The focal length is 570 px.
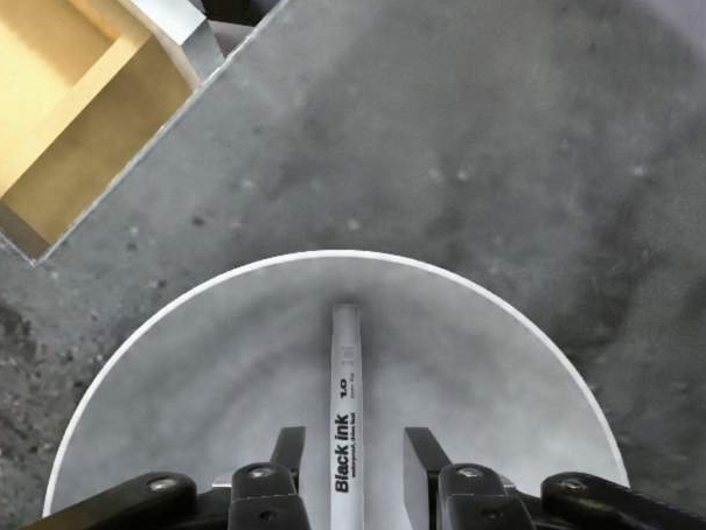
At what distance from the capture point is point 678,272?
0.24 metres

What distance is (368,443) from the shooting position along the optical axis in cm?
22.8

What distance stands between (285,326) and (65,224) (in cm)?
24.6

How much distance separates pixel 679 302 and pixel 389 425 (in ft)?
0.42

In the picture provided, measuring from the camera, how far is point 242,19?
1.00m

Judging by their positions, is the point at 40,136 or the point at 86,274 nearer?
the point at 86,274

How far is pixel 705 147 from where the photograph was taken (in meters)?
0.24

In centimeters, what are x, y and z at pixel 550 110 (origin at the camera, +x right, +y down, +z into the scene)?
(8.1, -6.4, 23.9)

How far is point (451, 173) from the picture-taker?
0.24 m

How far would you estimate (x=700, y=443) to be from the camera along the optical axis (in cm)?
23.8

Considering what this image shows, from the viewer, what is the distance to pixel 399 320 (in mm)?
214

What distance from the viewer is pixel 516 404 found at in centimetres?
20.6

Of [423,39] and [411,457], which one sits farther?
[423,39]

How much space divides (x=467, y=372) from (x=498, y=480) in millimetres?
106

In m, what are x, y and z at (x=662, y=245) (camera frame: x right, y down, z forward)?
(0.126, -0.008, 0.240)

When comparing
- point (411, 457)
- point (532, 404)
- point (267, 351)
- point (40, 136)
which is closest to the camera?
point (411, 457)

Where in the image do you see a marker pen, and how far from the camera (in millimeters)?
(351, 515), 200 millimeters

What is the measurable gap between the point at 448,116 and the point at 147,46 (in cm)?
17.7
